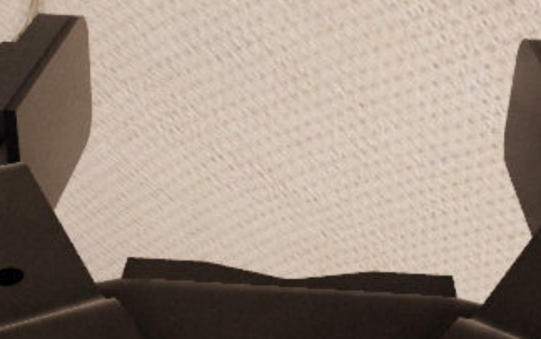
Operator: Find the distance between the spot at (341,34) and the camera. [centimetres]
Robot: Roughly 51.5 centimetres.
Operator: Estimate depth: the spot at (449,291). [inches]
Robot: The depth is 3.5 inches.
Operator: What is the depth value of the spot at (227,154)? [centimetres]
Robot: The depth is 61.3 centimetres.
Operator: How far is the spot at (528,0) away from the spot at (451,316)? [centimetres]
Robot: Best guess: 41.5 centimetres.
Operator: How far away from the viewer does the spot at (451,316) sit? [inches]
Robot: The camera is 3.3 inches from the spot at (451,316).
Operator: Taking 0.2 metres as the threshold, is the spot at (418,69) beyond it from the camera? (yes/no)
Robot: Yes
